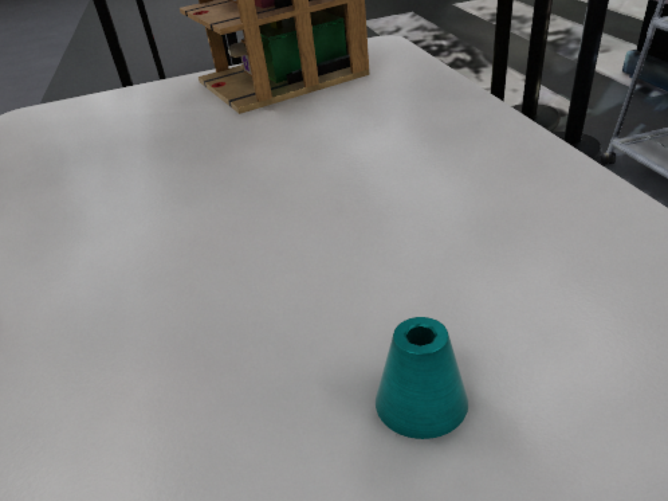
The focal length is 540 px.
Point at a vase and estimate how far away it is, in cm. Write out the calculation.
Position in the image: (421, 406)
Endpoints: (421, 317), (421, 438)
Size in the image = 438 − 317 = 121 px
Actual size ≈ 6.2 cm
Depth = focal length × actual size / size in the image = 540 × 6.2 / 121 = 27.7 cm
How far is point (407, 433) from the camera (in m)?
0.28
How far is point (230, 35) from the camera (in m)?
1.51
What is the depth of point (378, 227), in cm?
42.7
